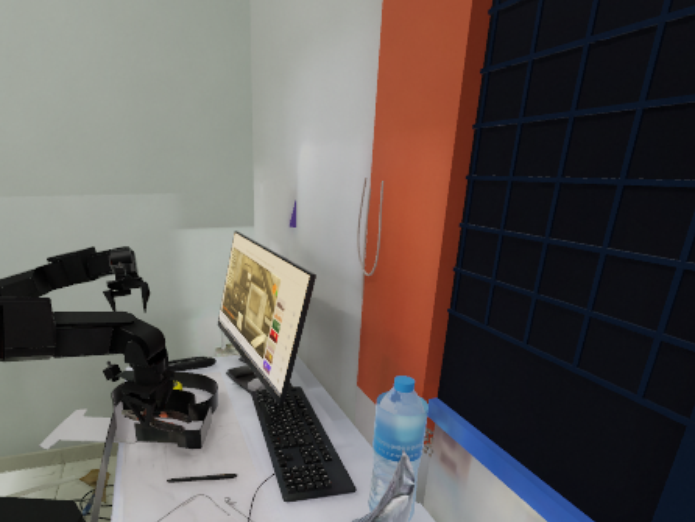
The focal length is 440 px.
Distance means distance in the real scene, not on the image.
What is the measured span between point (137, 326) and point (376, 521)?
57.8 cm

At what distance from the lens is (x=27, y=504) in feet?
4.021

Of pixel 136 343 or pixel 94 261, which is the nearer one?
pixel 136 343

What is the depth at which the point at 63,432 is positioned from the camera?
901 millimetres

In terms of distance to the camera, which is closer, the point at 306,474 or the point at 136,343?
the point at 136,343

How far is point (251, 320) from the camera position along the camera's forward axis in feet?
3.759

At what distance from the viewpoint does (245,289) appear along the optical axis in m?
1.212

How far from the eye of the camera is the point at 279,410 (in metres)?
1.057

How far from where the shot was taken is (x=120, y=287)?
1239 mm

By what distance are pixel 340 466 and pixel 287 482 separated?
126 mm

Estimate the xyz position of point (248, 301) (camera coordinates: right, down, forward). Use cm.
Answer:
(-27.8, 11.6, 118.1)

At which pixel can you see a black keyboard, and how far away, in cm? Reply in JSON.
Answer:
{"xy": [310, 462], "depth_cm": 86.9}

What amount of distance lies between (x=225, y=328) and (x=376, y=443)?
0.735m

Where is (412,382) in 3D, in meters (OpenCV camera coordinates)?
(0.100, 0.201, 0.716)

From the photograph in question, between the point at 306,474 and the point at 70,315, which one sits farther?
the point at 306,474

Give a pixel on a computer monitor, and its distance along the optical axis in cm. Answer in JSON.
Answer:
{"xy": [281, 287], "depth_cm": 102.4}

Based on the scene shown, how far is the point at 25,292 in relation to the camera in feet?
3.802

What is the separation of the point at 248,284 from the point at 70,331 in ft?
1.748

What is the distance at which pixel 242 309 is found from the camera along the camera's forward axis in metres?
1.212
